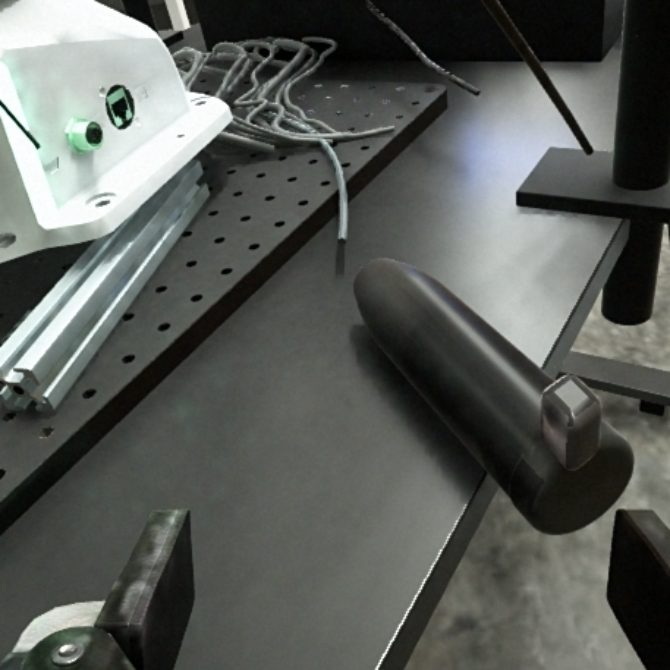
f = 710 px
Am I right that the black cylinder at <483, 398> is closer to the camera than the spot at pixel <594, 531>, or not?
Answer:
yes
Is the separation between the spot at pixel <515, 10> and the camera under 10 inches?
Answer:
no
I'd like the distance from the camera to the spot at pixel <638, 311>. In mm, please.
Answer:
429 millimeters
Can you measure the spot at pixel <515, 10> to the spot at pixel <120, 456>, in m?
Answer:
0.470 meters
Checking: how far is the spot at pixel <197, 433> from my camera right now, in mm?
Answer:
305 millimeters
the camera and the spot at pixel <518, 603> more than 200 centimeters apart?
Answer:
no
